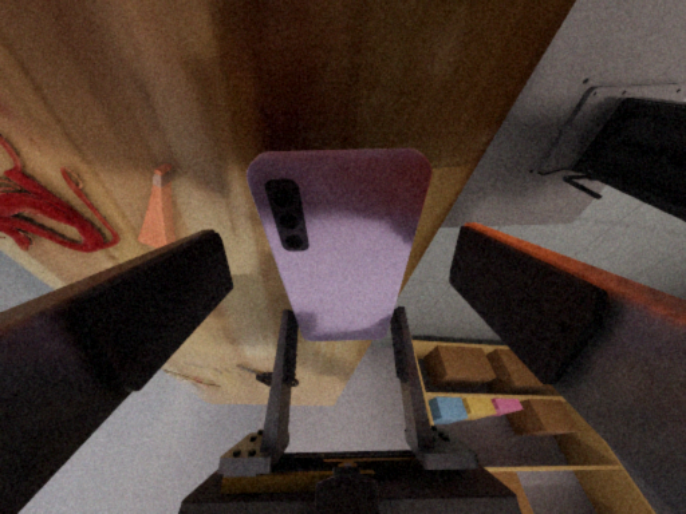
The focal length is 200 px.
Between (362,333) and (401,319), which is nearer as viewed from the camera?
(401,319)

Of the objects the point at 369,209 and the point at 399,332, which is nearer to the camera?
the point at 369,209

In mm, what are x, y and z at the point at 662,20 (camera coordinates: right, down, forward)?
(575, -425, 367)

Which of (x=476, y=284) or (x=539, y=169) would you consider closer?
(x=476, y=284)

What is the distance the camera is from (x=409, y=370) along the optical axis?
0.124 m

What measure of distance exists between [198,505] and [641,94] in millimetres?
893

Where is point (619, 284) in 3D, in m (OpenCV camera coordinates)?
(0.047, 0.005, 0.035)

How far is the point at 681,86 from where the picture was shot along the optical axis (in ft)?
1.376

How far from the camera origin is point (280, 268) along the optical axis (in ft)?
0.358

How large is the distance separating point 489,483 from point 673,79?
2.766 feet

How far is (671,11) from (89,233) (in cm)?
90.7

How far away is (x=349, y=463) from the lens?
0.358 feet

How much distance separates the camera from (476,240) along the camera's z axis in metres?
0.065

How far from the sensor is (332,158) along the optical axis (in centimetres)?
7.1

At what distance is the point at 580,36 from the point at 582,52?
2.9cm

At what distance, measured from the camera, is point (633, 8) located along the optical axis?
1.170 ft

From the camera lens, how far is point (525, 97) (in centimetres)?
44.1
